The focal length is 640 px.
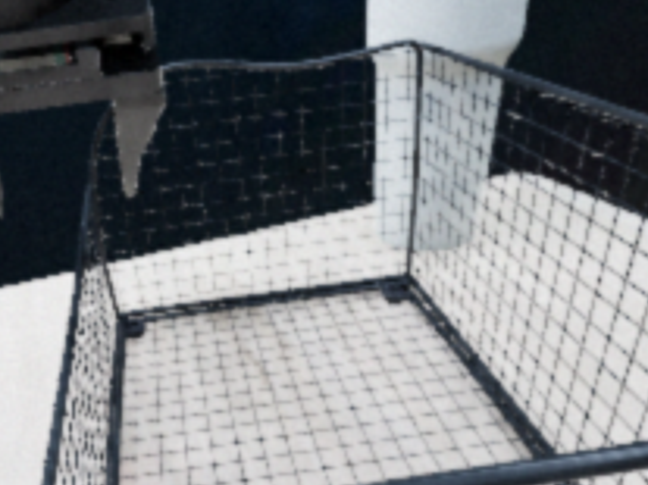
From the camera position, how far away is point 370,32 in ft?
1.54

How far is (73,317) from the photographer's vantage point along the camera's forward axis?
23.5 centimetres

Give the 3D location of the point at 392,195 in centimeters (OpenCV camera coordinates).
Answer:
(4.2, -3.2, 50.5)

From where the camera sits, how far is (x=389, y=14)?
44.7 centimetres

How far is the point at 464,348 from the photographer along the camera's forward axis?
385 millimetres

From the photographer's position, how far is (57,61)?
0.21m

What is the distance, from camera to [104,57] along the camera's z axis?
8.92 inches

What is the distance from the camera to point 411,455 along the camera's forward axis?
1.007 ft

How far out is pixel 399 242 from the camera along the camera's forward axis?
517 millimetres

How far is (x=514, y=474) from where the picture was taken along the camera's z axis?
0.305ft

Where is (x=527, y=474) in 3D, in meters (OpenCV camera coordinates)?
(0.026, 0.032, 0.093)
